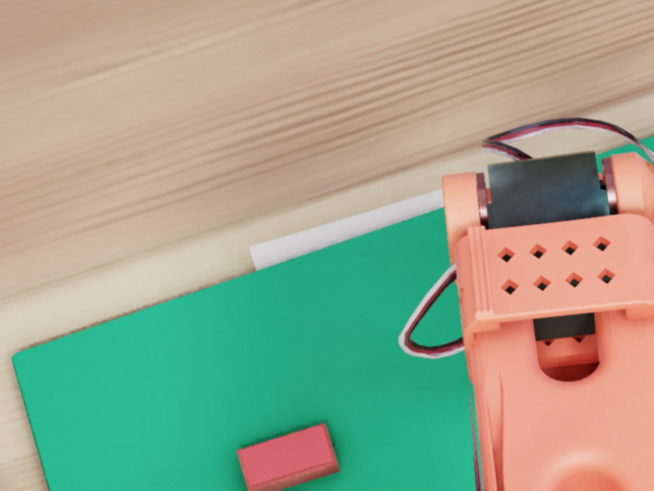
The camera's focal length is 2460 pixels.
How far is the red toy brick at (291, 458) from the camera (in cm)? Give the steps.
True span ≈ 3.2 cm
Edge pixels: (243, 474), (332, 446)
Span in pixels = √((332 − 243)² + (474 − 446)²) = 93 px
Distance = focal length × true span / span in pixels = 2460 × 3.2 / 93 = 84.6 cm
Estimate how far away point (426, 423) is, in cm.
84.5
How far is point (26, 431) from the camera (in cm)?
87.2
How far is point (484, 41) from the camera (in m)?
0.918
